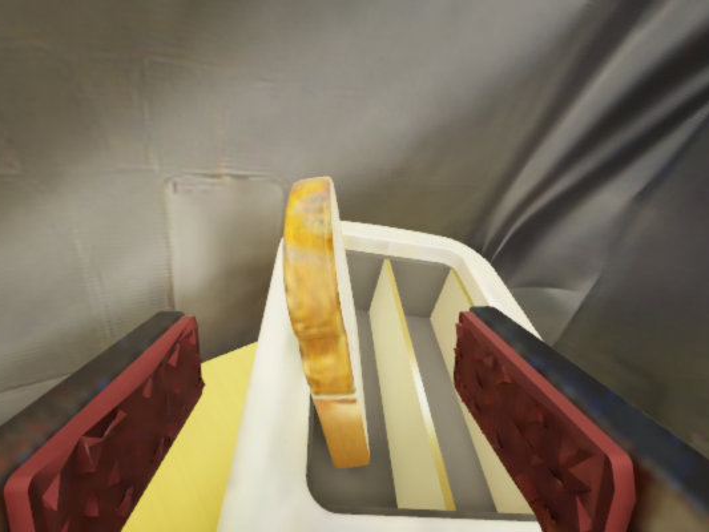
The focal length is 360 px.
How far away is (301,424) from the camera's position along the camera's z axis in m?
0.106

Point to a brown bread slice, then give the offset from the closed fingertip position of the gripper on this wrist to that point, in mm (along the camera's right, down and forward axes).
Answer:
[333,337], offset (-2, 5, 39)

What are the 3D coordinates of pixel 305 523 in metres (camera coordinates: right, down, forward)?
(-0.012, 0.061, 0.085)

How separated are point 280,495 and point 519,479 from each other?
2.53 inches

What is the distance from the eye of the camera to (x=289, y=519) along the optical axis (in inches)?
3.35

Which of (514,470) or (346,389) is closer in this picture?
(514,470)

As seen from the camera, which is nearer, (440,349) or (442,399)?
(442,399)

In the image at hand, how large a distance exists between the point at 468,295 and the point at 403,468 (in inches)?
3.85

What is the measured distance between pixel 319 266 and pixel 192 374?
4.6 centimetres

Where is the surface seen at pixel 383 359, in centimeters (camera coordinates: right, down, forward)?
(1.5, 5.0, 18.9)

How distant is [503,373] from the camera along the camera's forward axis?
5.2 centimetres

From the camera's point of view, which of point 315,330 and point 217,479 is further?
point 217,479

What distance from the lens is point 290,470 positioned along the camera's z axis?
94 millimetres

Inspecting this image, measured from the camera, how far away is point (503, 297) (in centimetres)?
18.8

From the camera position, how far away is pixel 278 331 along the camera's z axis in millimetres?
135

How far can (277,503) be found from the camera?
0.087 m

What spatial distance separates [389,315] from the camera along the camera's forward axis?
7.51 inches

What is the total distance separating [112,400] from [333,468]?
0.129 meters
